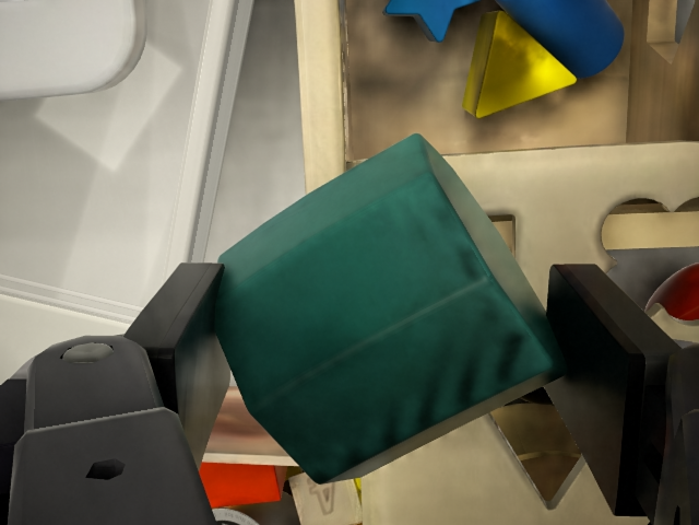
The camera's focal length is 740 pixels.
Projected onto the approach axis, the distance from the fingertips to the yellow block at (507, 77) comes to 6.5 inches.
With the gripper as reference, the yellow block at (507, 77) sits to the right.
In the wrist camera image, pointing straight at the yellow block at (507, 77) requires the gripper to move up.
